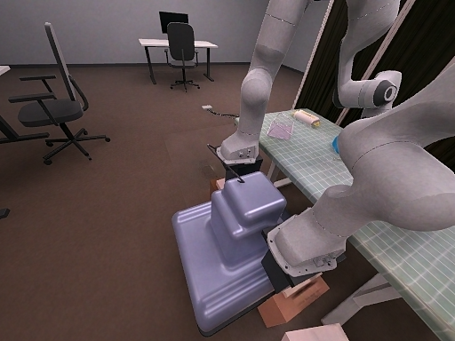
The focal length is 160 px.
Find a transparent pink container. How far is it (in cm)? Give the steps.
Position in the image: (286, 128)
Opposite edges: (271, 123), (292, 130)
Size in the image = √((292 - 271)² + (130 - 123)²) = 22 px
Physical size ≈ 15.4 cm
Distance from the camera = focal length × physical size / size in the image = 160 × 15.4 / 22 = 112.0 cm
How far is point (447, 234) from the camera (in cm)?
62.2
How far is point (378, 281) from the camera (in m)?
1.12
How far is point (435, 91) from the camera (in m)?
0.23
